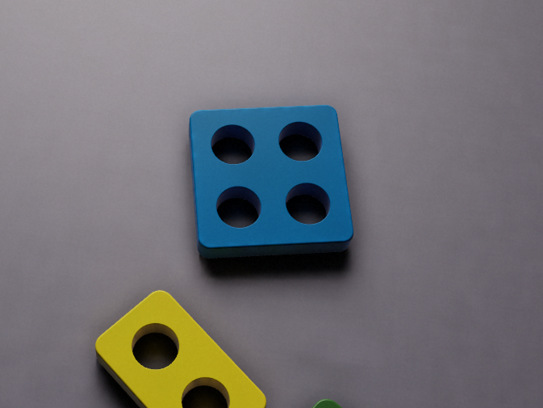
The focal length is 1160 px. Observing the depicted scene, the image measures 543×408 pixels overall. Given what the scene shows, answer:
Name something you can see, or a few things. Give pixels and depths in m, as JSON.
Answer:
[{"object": "blue square", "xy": [266, 125], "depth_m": 0.342}]

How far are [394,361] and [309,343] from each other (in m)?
0.024

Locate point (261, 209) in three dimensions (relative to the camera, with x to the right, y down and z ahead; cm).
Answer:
(-0.3, 0.2, 33.1)

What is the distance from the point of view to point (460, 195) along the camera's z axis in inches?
13.74

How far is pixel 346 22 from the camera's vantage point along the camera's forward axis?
0.370 metres

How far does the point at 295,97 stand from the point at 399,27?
43mm

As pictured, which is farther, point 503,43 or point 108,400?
point 503,43

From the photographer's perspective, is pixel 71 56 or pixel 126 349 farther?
pixel 71 56

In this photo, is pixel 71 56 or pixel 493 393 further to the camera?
pixel 71 56

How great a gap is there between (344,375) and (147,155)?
0.087m

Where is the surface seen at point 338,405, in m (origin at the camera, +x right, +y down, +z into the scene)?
(0.018, 0.053, 0.311)

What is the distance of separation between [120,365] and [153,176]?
0.061 m

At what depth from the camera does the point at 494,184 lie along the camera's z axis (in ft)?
1.153

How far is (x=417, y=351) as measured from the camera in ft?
1.076

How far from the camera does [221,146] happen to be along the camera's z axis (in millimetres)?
348

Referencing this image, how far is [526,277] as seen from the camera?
34.0cm

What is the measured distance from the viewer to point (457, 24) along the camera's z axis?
0.373m

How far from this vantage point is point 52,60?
35.4cm
